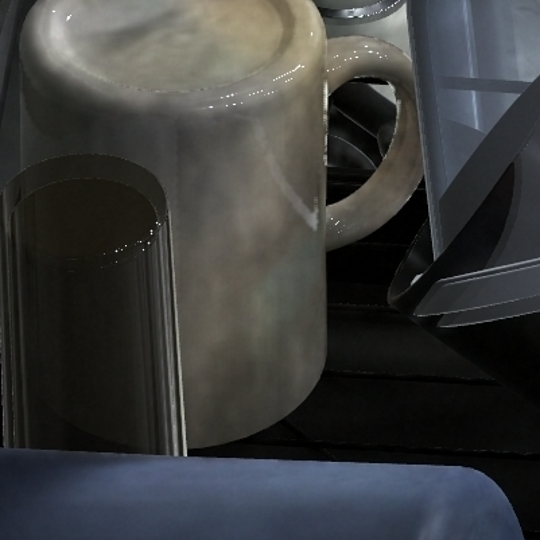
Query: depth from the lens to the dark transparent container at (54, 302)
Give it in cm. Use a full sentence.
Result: The distance between the camera and the dark transparent container at (54, 302) comes out to 48.6 cm.
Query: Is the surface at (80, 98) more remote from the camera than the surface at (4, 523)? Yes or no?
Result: yes
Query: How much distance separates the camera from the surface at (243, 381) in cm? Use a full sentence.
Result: The z-distance from the camera to the surface at (243, 381) is 58.1 cm.
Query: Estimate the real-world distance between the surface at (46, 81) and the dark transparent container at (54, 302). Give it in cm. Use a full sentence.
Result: Taking depth into account, the surface at (46, 81) and the dark transparent container at (54, 302) are 7.5 cm apart.
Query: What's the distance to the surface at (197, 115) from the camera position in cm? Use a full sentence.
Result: In this image, the depth of the surface at (197, 115) is roughly 53.1 cm.
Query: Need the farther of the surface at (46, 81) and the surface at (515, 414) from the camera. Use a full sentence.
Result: As for the surface at (46, 81) and the surface at (515, 414), the farther away is the surface at (515, 414).
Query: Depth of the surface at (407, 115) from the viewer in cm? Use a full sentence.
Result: Along the camera's viewing axis, the surface at (407, 115) is 60.2 cm out.
